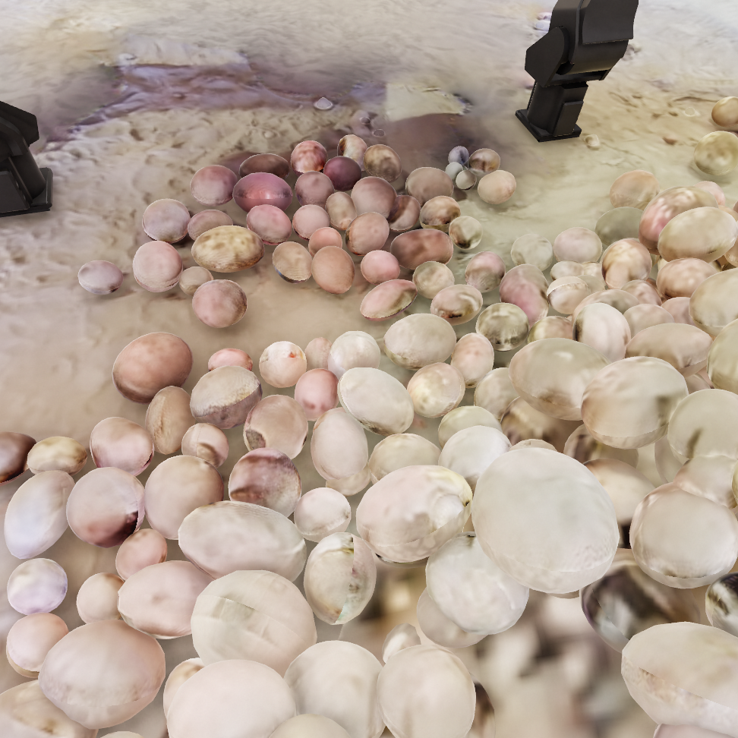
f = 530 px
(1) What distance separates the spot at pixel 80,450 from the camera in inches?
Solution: 14.6 inches
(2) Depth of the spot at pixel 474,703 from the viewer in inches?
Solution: 9.6 inches
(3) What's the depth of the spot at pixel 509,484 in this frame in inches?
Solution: 8.5 inches
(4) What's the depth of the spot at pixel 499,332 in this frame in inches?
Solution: 17.1 inches
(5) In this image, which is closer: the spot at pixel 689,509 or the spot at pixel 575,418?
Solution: the spot at pixel 689,509
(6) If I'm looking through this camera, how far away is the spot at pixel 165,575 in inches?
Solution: 12.0 inches
